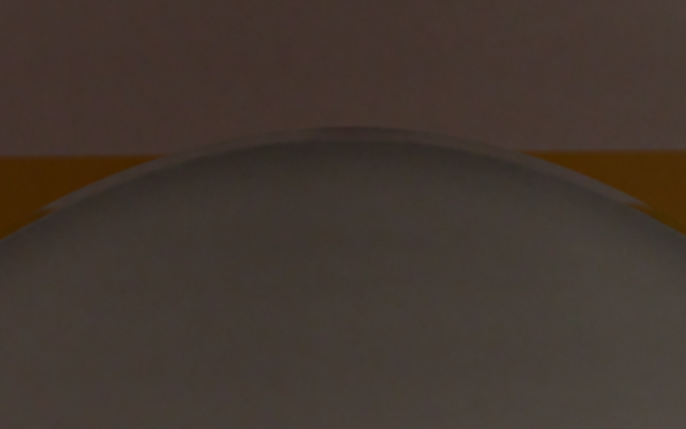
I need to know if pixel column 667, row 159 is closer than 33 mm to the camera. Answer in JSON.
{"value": true}
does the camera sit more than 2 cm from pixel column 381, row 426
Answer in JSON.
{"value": true}
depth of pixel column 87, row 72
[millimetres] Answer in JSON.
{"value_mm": 20}
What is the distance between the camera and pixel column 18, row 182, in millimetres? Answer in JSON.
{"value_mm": 16}
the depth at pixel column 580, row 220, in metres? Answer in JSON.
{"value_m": 0.043}
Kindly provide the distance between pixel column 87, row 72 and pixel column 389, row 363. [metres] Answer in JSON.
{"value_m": 0.025}
